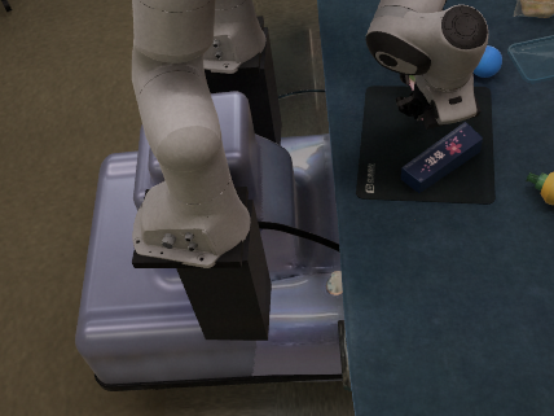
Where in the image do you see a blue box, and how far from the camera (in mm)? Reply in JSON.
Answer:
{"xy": [430, 158], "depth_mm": 1359}

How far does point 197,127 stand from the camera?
3.268 ft

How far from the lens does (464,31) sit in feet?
3.552

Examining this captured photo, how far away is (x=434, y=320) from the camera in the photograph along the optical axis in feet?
3.974

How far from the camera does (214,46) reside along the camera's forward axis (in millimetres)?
1558

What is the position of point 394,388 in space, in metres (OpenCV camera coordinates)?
(0.184, 0.283, 1.150)

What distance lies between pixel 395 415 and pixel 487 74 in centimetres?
73.3

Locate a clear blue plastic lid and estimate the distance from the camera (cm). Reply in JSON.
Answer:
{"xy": [536, 57], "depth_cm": 153.1}

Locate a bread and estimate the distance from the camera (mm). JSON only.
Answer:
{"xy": [541, 4], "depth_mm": 1576}

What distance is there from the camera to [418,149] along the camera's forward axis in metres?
1.425

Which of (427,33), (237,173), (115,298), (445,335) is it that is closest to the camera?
(427,33)

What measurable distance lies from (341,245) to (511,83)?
516mm

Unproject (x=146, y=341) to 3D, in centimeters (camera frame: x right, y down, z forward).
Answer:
(-29.9, 30.6, 164.4)

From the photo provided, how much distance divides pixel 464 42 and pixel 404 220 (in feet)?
1.213

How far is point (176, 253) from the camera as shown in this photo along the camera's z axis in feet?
4.320

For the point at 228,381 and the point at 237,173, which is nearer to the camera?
the point at 237,173

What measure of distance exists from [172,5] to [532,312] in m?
0.752

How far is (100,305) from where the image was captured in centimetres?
170.7

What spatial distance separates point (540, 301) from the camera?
121.4cm

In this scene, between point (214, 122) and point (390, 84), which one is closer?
point (214, 122)
